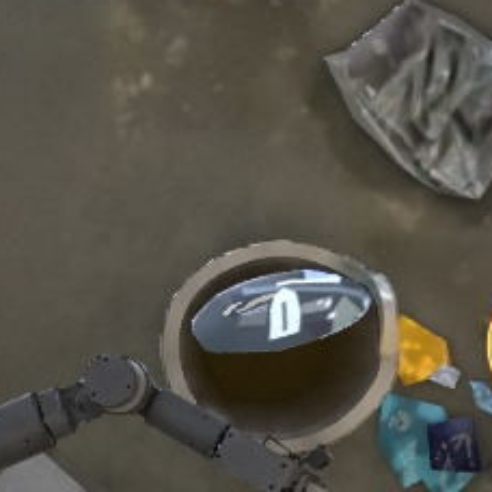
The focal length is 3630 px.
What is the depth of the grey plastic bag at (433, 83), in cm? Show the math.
True size ~ 18.7 cm
Opposite edges: (386, 149), (474, 28)
Size in pixels = sqrt((474 - 386)**2 + (149 - 28)**2) = 150 px
Distance = focal length * true size / size in pixels = 3630 * 18.7 / 150 = 452.5 cm
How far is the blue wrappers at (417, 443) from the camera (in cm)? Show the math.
True size ~ 12.8 cm
Opposite edges: (377, 437), (478, 453)
Size in pixels = sqrt((478 - 377)**2 + (453 - 437)**2) = 102 px
Distance = focal length * true size / size in pixels = 3630 * 12.8 / 102 = 455.5 cm
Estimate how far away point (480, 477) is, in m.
4.444
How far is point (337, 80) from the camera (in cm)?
451.0
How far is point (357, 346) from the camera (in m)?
4.356
